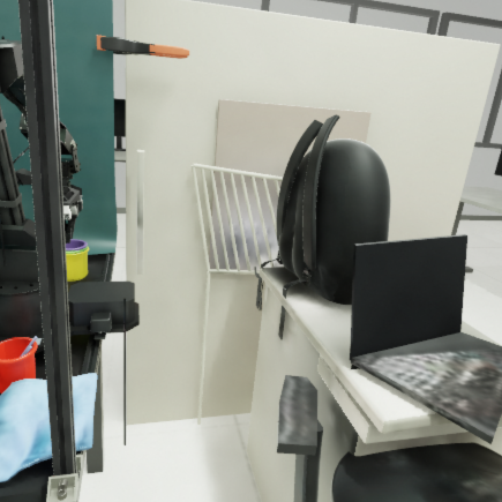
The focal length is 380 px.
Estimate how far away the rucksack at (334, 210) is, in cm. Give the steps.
Real span ≈ 38.7 cm
Endpoints: (314, 291), (352, 139)
Span in the image = √((352 − 314)² + (291 − 139)²) = 157 px
Depth = focal length × real span ÷ span in the image = 380 × 38.7 ÷ 157 = 93.7 cm
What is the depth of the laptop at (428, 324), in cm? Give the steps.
Real span ≈ 31.4 cm
Endpoints: (421, 237), (436, 412)
Span in the image = √((436 − 421)² + (412 − 237)²) = 176 px
Depth = focal length × real span ÷ span in the image = 380 × 31.4 ÷ 176 = 67.8 cm
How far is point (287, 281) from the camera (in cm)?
106.3
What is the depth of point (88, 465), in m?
1.23
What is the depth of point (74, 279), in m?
0.92
